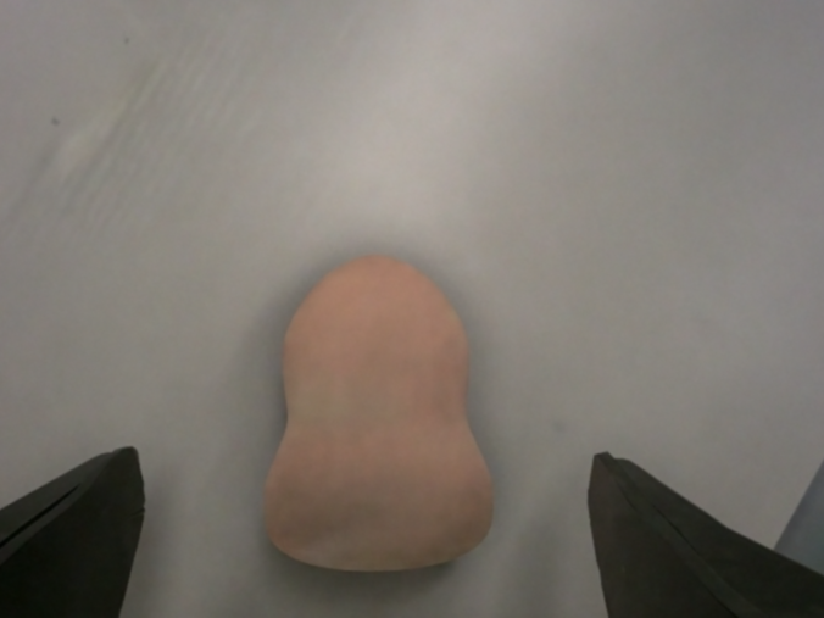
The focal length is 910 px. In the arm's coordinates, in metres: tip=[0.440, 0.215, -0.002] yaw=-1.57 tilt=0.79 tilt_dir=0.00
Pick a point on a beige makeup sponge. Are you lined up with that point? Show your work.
Beige makeup sponge: at (391, 329)
Where the gripper would land if it went straight down: (375, 438)
Gap right in the image ≈ 0.002 m
Gap up in the image ≈ 0.017 m
Image right, in the arm's axes = (cos(yaw), sin(yaw)) = (cos(-1.57), sin(-1.57)) = (0.001, -1.000)
Image up, in the arm's axes = (-sin(yaw), cos(yaw)) = (1.000, 0.001)
Move = gap right * image right + gap up * image up = 0.002 * (0.001, -1.000) + 0.017 * (1.000, 0.001) = (0.017, -0.002) m
Target = tip + move = (0.440, 0.215) + (0.017, -0.002) = (0.457, 0.213) m
Distance to move = sqrt(0.017^2 + (-0.002)^2) = 0.017 m
Lined up (within 0.02 m)? 0.017 < 0.02, so yes
